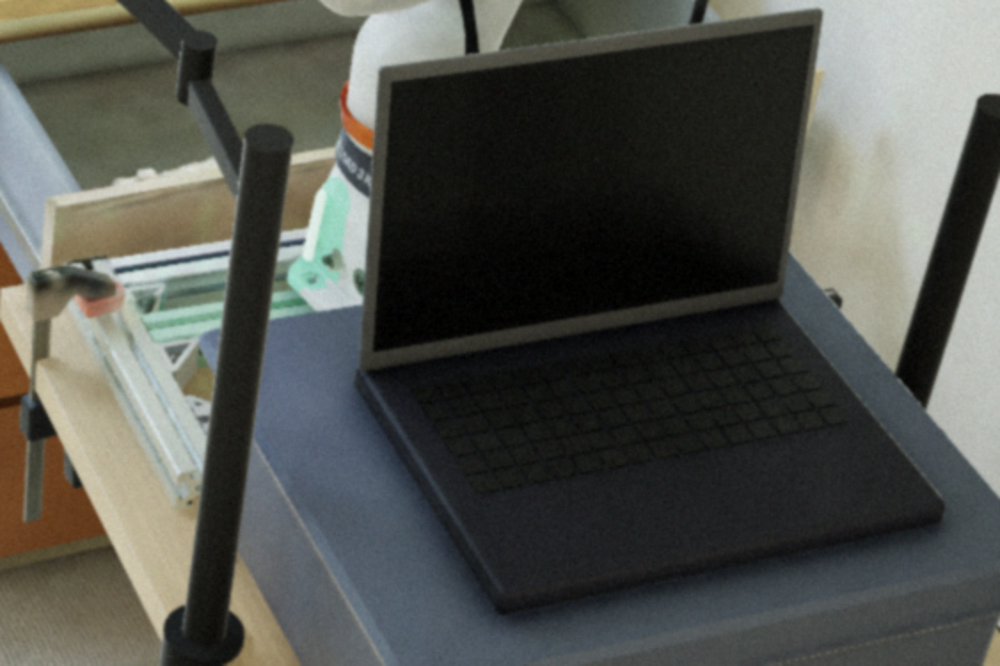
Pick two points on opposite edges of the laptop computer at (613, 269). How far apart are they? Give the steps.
True size ≈ 38.0 cm
Edges: (565, 40), (678, 578)
Size in the image = √((678 - 565)² + (578 - 40)²) = 550 px
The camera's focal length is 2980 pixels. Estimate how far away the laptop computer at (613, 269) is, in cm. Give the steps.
Depth = focal length · true size / size in the image = 2980 · 38.0 / 550 = 205.9 cm
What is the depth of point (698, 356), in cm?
219.3
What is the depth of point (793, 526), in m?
2.050
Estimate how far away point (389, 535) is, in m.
2.033
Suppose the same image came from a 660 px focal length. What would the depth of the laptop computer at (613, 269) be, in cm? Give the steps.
Depth = focal length · true size / size in the image = 660 · 38.0 / 550 = 45.6 cm
